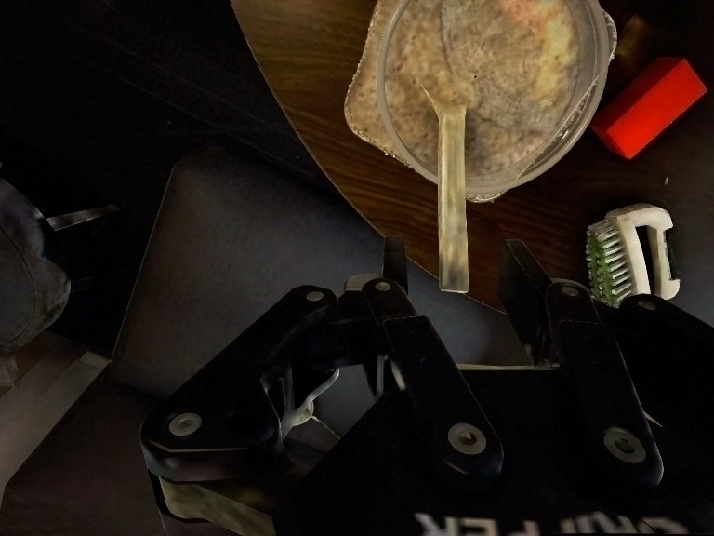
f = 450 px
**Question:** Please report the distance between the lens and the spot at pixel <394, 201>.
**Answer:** Around 345 mm

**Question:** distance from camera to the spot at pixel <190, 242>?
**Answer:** Around 1154 mm

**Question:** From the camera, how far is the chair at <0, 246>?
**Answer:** Around 1039 mm

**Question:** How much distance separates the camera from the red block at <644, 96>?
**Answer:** Around 278 mm

